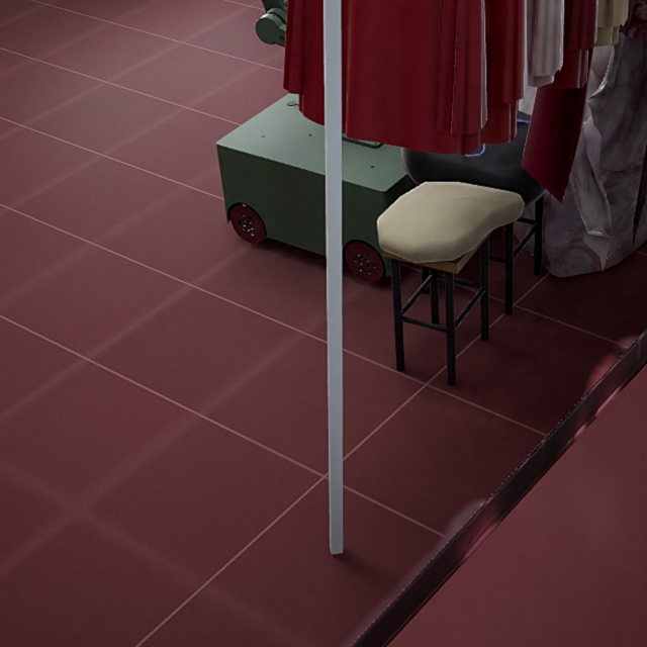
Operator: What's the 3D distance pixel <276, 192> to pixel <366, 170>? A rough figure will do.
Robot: 1 ft
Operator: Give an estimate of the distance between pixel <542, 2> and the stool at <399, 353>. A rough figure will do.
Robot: 4 ft
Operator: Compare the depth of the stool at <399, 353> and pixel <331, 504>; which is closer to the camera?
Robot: pixel <331, 504>
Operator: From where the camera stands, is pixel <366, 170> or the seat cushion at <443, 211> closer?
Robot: the seat cushion at <443, 211>
